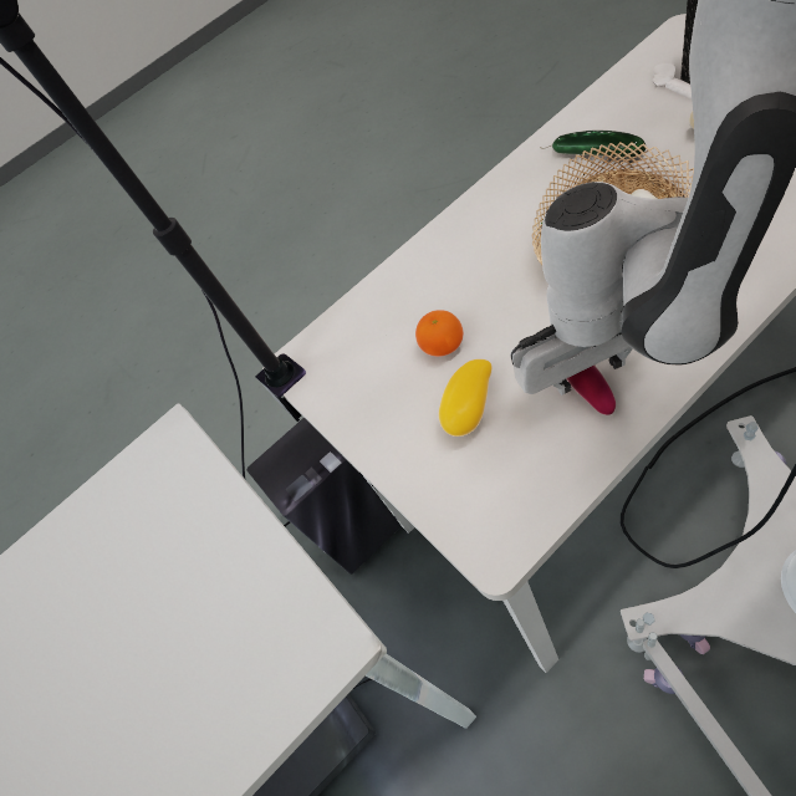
To grasp the yellow mango, the gripper must open about 61 millimetres.
Straight-line distance, the yellow mango at (463, 401) to the white long-handled utensil at (666, 78): 853 millimetres.
The camera depth at the tan wicker basket is 1018 millimetres.
